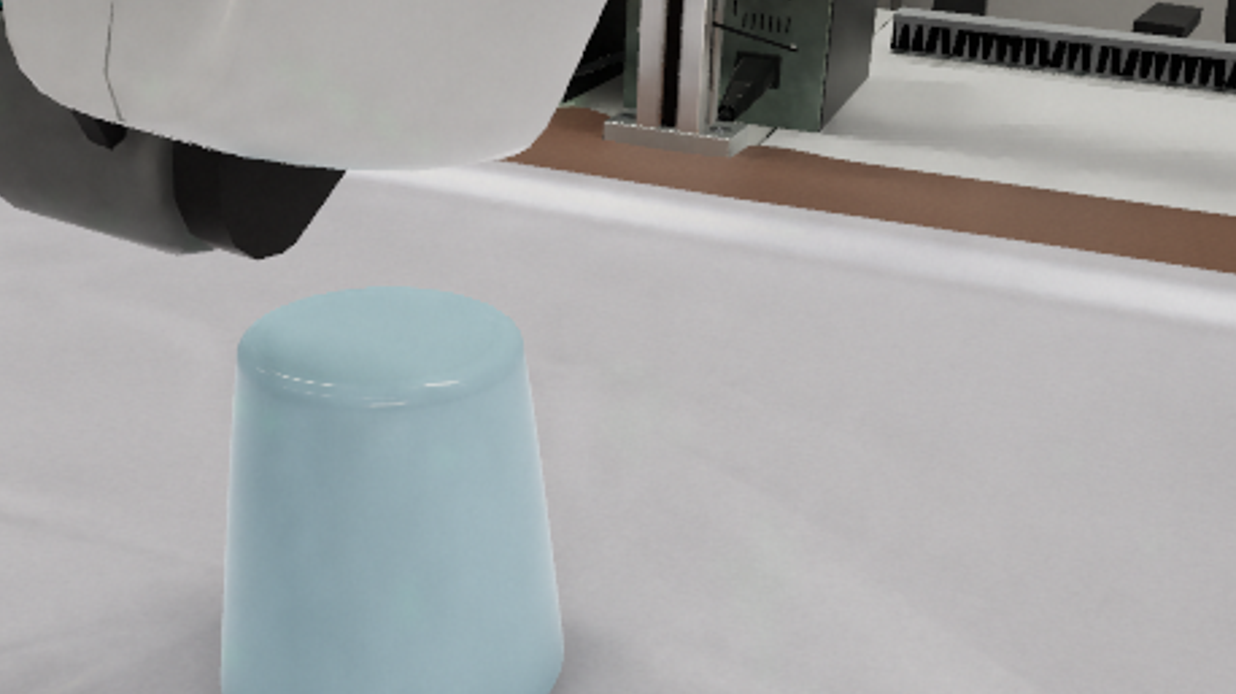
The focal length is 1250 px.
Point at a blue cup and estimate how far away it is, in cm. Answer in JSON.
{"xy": [325, 638], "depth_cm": 24.9}
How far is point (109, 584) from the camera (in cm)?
31.1
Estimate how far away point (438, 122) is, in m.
0.125
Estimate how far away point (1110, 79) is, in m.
1.132
